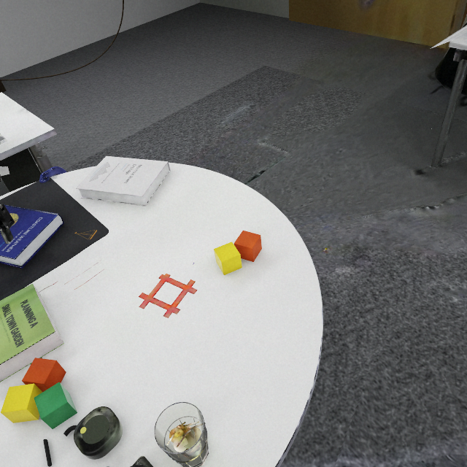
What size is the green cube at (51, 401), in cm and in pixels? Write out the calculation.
True size ≈ 7.0 cm
Edges: (45, 390), (64, 421)
Size in the image = √((64 - 45)² + (421 - 390)²) = 36 px
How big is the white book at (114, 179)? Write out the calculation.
True size ≈ 24.5 cm
Edges: (85, 177), (161, 184)
Size in the image = √((161 - 85)² + (184 - 177)²) = 76 px
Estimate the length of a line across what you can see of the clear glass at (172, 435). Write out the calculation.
True size ≈ 8.0 cm
Edges: (154, 437), (207, 432)
Size in the image = √((207 - 154)² + (437 - 432)²) = 53 px
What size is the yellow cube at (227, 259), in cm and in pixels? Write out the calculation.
True size ≈ 6.8 cm
Edges: (222, 245), (233, 271)
Size in the image = √((233 - 222)² + (271 - 245)²) = 28 px
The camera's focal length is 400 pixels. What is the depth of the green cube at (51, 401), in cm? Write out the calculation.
Distance = focal length × true size / size in the image = 400 × 7.0 / 36 = 77.8 cm
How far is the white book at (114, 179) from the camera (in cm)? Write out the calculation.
Distance = focal length × true size / size in the image = 400 × 24.5 / 76 = 128.9 cm
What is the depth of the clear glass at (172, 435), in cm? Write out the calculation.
Distance = focal length × true size / size in the image = 400 × 8.0 / 53 = 60.4 cm
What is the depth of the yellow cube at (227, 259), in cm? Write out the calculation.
Distance = focal length × true size / size in the image = 400 × 6.8 / 28 = 97.1 cm
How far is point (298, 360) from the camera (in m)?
0.80
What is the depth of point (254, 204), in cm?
115.4
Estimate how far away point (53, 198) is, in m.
1.28
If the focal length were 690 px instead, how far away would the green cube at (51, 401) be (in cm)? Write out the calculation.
Distance = focal length × true size / size in the image = 690 × 7.0 / 36 = 134.2 cm
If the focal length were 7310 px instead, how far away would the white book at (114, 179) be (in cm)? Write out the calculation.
Distance = focal length × true size / size in the image = 7310 × 24.5 / 76 = 2356.5 cm
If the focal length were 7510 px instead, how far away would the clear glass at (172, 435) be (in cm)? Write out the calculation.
Distance = focal length × true size / size in the image = 7510 × 8.0 / 53 = 1133.6 cm
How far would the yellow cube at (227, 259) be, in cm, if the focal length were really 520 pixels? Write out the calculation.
Distance = focal length × true size / size in the image = 520 × 6.8 / 28 = 126.3 cm
